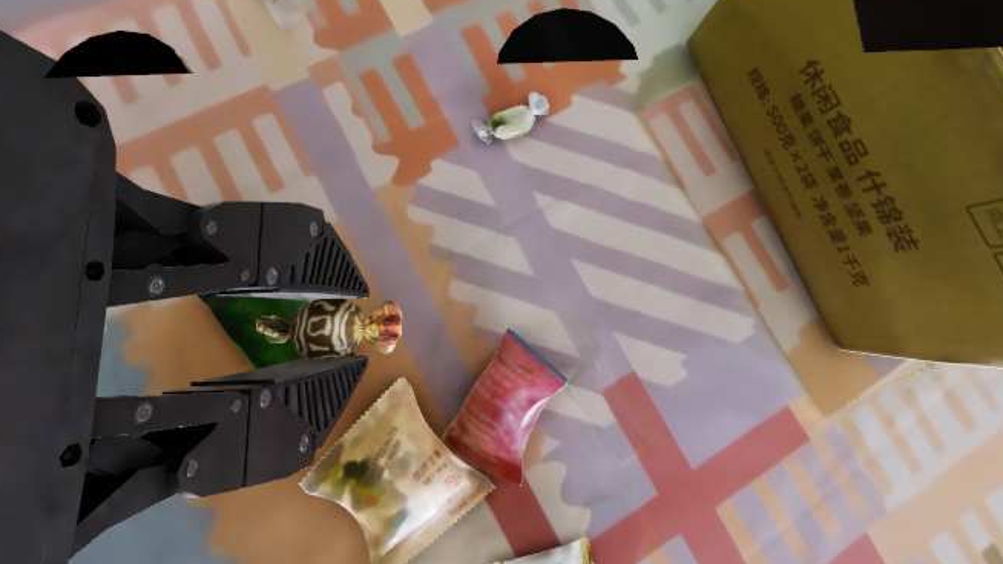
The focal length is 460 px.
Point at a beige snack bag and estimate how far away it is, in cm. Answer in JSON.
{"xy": [374, 474], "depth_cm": 22.8}
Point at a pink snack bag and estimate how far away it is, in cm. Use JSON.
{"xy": [497, 437], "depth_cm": 23.6}
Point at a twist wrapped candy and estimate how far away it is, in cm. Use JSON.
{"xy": [513, 120], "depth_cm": 28.9}
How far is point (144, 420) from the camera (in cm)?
8.7
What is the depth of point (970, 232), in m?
0.19
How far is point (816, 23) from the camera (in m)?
0.22
